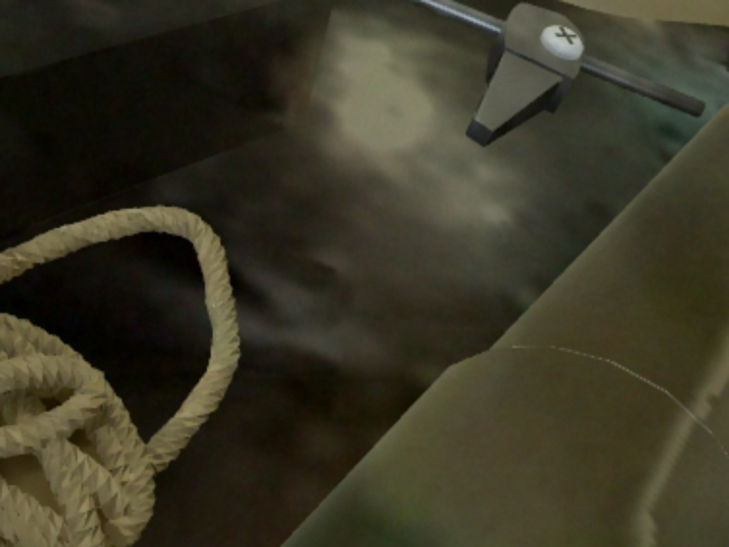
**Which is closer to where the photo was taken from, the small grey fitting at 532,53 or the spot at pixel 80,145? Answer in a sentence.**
The spot at pixel 80,145 is closest.

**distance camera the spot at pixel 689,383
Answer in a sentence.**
The depth is 11.8 cm.

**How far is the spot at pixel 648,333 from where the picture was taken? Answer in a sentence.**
That's 12.3 cm.

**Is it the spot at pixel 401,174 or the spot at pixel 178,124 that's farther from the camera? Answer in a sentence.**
My answer is the spot at pixel 401,174.

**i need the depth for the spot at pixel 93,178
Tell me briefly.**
Approximately 15.7 cm.

